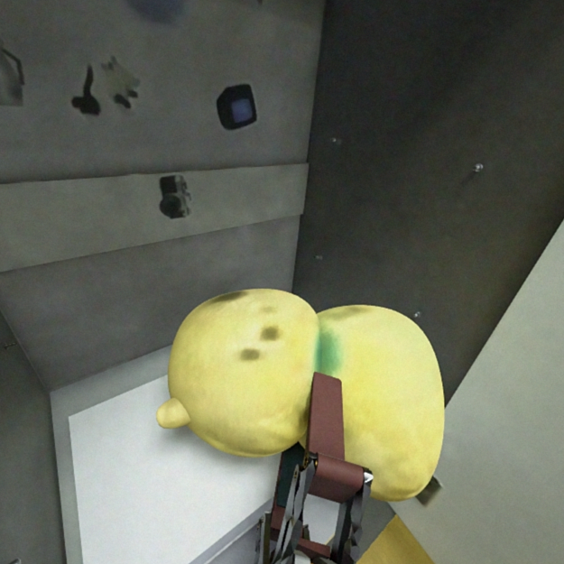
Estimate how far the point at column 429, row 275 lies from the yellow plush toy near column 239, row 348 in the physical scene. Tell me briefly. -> Somewhere around 22.1 centimetres.
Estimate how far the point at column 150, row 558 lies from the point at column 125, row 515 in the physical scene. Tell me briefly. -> Somewhere around 3.6 centimetres.
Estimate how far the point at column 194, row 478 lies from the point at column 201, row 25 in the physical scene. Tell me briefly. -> Somewhere around 39.7 centimetres.
